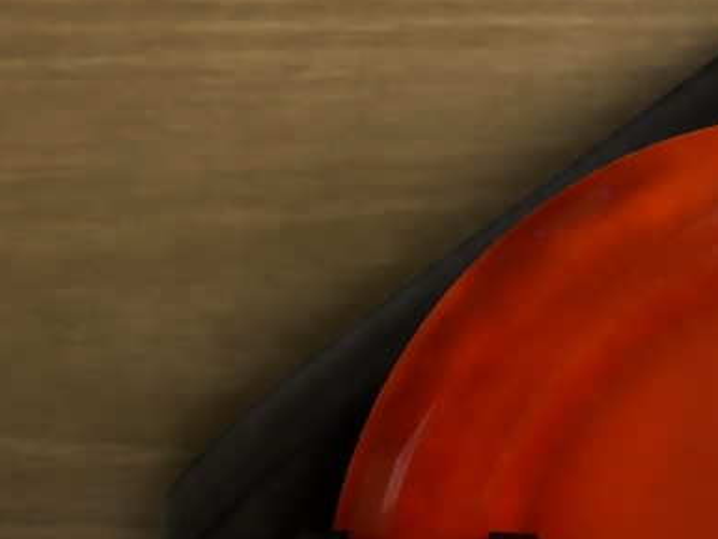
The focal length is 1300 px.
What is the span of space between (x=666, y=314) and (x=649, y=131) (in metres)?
0.051

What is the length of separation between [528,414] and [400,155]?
0.092m

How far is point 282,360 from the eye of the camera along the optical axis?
26.0 cm

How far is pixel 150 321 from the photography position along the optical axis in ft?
0.844

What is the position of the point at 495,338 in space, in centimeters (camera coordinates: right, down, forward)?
(1.9, 1.0, 18.0)

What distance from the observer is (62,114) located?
252mm

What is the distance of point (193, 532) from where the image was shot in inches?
7.85

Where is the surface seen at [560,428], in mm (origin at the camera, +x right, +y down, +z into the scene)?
(29, 23, 189)

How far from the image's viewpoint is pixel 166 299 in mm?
257

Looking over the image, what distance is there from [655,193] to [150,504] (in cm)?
12.7

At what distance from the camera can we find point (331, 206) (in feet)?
0.850

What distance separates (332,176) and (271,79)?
23 mm

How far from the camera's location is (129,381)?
25.8cm

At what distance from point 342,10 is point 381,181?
35 millimetres

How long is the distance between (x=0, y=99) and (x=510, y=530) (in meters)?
0.130

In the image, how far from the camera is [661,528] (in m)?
0.192

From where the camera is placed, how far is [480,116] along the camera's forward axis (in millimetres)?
261

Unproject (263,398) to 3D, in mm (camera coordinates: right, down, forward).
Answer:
(-18, 24, 247)
